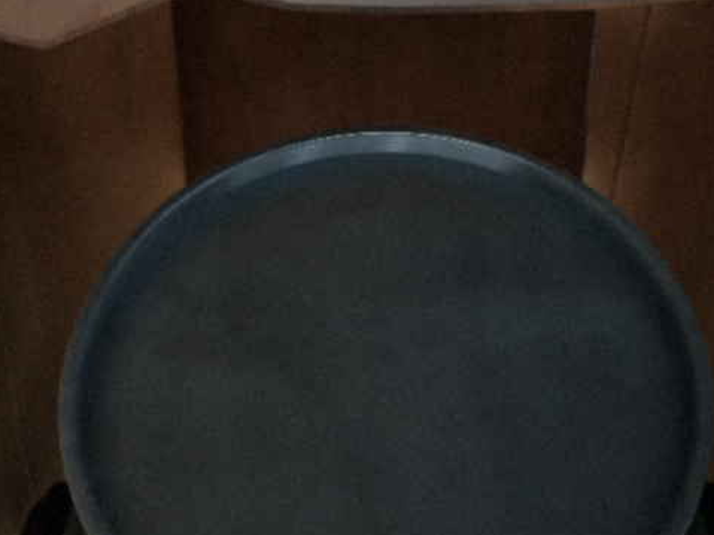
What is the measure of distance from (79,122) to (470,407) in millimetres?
159

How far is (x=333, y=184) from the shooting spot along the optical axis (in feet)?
0.40

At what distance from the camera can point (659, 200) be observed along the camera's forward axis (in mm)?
230

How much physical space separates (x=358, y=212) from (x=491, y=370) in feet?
0.09

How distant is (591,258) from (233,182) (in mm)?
43

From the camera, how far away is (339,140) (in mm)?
122

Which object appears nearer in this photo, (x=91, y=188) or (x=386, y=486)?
(x=386, y=486)

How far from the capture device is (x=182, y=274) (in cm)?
11.4

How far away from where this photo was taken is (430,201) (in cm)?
12.0

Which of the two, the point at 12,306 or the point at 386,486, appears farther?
the point at 12,306

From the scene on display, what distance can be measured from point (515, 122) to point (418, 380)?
0.31 meters

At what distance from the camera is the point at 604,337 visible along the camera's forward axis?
0.355 feet

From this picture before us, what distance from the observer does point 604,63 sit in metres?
0.33

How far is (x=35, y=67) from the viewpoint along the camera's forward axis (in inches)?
8.09

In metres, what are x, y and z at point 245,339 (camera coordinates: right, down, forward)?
(-0.012, 0.008, 0.109)

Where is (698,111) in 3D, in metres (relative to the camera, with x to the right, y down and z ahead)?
(0.072, -0.033, 0.211)

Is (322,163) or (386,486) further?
(322,163)
